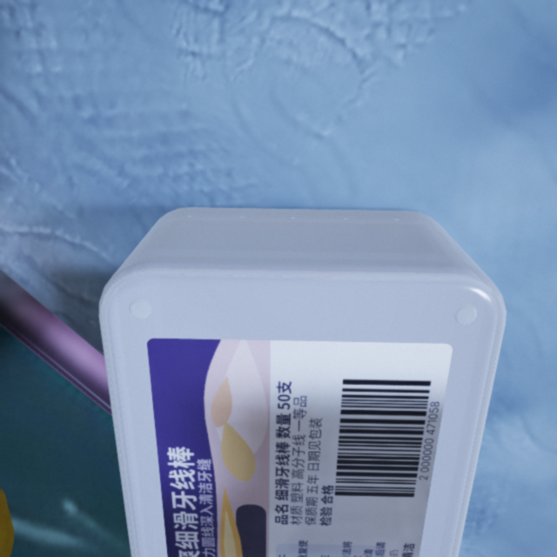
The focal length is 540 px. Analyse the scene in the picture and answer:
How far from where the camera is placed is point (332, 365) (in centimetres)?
8.0

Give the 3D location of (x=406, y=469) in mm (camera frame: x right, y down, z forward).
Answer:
(21, 31, 88)

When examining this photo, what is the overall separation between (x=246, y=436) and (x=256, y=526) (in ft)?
0.06

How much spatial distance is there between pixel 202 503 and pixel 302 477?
1.8cm

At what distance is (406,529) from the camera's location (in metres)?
0.09

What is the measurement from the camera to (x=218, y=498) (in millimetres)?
91

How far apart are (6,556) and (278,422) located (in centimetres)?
5.5

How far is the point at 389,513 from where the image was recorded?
9.1 cm

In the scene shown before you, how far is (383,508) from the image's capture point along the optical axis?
9.1cm

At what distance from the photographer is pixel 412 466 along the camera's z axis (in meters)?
0.09

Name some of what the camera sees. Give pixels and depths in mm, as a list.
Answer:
- labelled plastic case [286, 452]: 87 mm

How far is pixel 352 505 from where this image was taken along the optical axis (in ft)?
0.30

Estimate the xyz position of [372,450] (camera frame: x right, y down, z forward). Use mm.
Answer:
(15, 28, 86)

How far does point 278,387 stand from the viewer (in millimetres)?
82

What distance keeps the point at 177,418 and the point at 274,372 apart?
0.058ft
